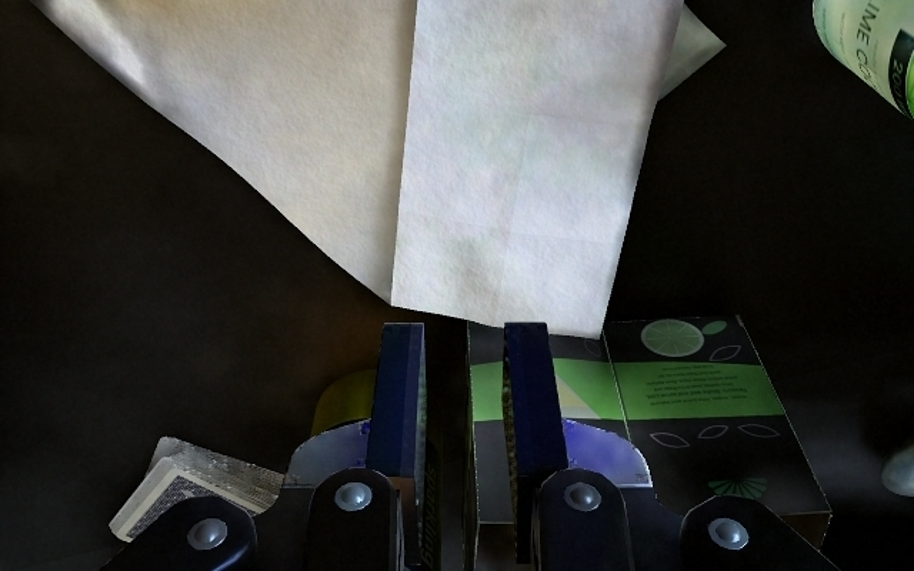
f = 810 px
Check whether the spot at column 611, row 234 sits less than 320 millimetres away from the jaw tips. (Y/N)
Y

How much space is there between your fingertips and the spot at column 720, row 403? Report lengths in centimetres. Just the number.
16.7

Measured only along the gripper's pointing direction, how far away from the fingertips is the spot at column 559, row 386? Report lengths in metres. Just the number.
0.110

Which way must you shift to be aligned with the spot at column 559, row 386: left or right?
right

